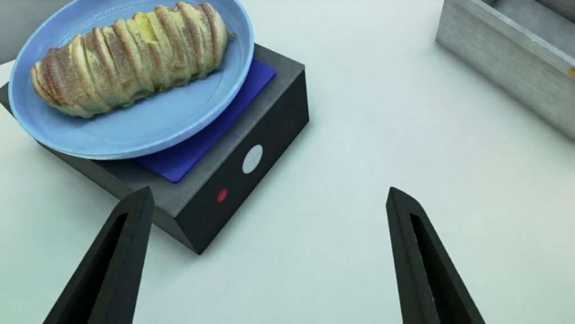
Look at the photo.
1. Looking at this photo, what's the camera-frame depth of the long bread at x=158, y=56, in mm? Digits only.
357
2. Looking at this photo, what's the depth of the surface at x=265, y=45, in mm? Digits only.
514
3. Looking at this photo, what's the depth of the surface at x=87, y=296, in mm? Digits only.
115
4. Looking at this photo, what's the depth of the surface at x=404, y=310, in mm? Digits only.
120
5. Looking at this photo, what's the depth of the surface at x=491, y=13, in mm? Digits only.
405
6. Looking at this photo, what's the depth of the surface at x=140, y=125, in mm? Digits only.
358
